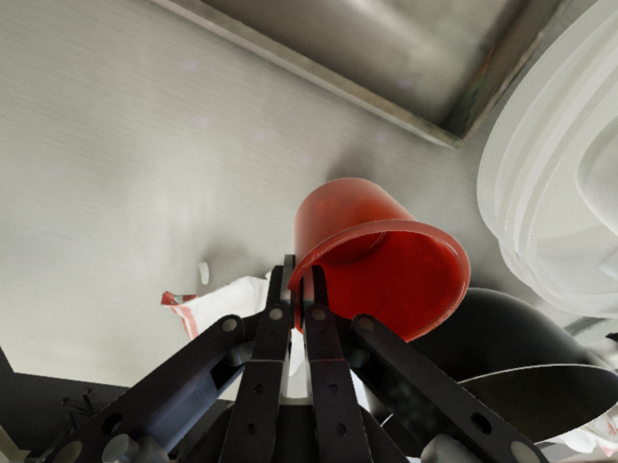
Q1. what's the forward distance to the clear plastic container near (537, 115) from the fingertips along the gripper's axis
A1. about 50mm

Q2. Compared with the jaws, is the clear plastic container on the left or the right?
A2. right

